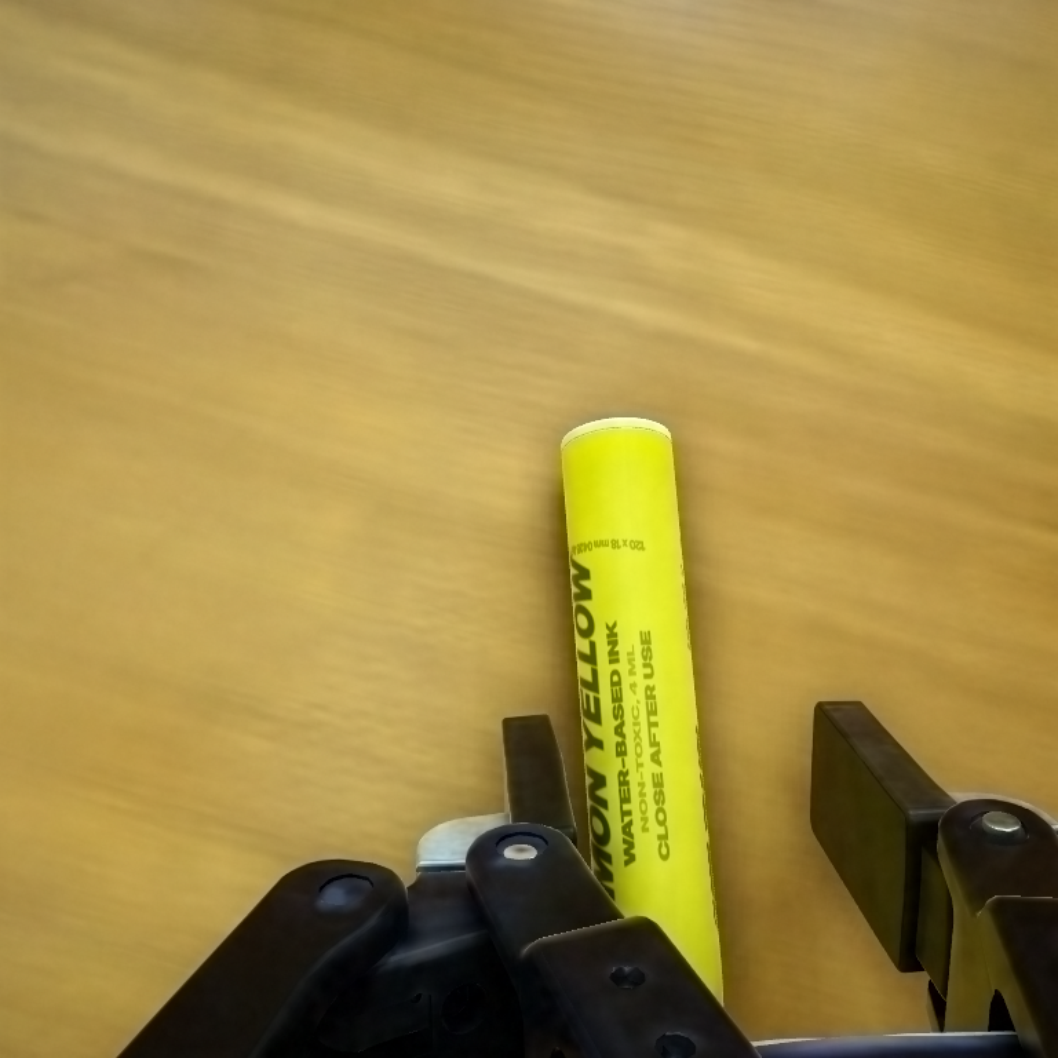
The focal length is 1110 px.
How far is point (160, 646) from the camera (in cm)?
17.9
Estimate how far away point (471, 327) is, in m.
0.202
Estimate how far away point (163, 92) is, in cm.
21.5
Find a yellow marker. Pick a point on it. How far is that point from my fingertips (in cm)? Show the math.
Where the fingertips would meet: at (677, 765), depth ~ 17.0 cm
Yellow marker: at (617, 678), depth ~ 16.4 cm
Forward = object depth - fingertip depth = 16.4 - 17.0 = -0.6 cm
Right of the fingertips ~ -1.0 cm
Down from the fingertips ~ -1.4 cm
Total distance = sqrt(forward**2 + right**2 + down**2) = sqrt((-0.6)**2 + (-1.0)**2 + (-1.4)**2) = 1.8 cm
